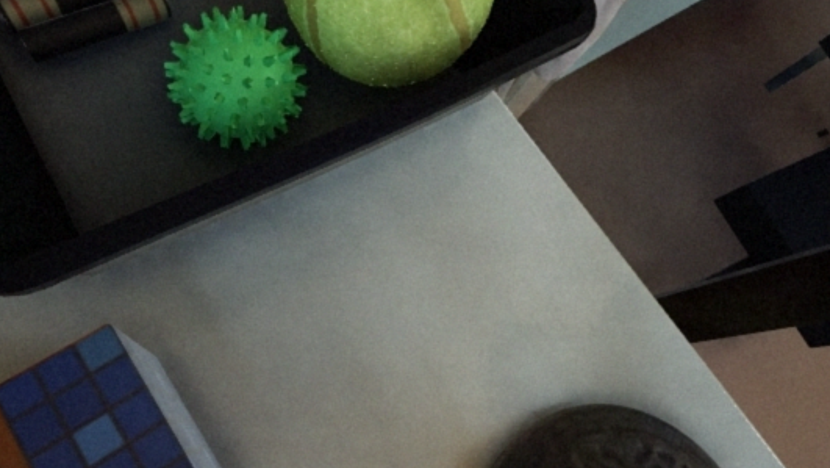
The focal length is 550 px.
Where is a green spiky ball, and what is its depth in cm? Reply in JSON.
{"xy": [260, 74], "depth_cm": 14.6}
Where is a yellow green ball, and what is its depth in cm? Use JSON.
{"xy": [411, 2], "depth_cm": 14.1}
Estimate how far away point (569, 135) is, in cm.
157.2
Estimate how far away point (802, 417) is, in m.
1.428
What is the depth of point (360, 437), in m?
0.155
